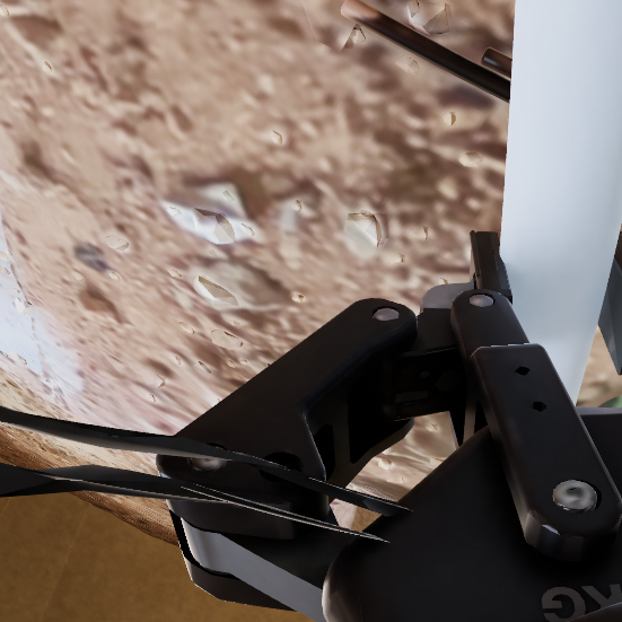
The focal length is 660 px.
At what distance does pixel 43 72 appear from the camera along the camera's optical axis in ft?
1.334

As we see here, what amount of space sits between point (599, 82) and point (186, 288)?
472mm

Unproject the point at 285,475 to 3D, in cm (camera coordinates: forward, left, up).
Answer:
(8.1, 0.4, -2.0)

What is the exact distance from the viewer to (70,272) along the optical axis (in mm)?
643

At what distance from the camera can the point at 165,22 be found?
0.339 meters

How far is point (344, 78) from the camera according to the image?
0.334 m

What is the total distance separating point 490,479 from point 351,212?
12.71 inches

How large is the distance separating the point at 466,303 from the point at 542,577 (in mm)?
63

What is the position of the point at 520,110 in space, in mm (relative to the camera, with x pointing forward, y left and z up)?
(113, -39, 37)

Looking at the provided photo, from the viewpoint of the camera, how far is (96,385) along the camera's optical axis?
941 mm

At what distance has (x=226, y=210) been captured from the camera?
17.36 inches

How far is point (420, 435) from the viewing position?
0.550 metres

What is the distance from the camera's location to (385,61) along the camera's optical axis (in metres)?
0.316

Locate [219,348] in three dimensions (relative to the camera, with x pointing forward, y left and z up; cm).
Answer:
(61.1, 8.5, -3.6)

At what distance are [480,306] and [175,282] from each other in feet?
1.488

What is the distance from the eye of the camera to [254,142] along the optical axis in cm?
38.9

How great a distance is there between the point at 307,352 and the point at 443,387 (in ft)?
0.097

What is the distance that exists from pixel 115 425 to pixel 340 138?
2.738 feet
